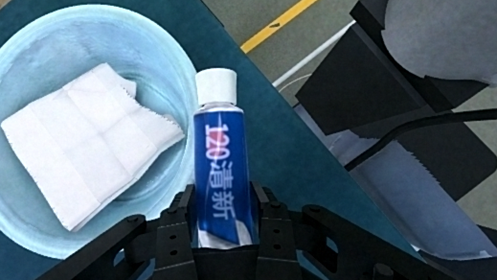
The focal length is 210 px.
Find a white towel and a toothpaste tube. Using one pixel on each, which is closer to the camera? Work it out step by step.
White towel: at (99, 114), depth ≈ 25.9 cm
Toothpaste tube: at (214, 213), depth ≈ 13.6 cm
Depths: 13.6 < 25.9
Answer: toothpaste tube
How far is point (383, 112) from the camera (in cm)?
33.2
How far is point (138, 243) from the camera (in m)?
0.100
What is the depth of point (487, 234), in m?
0.462
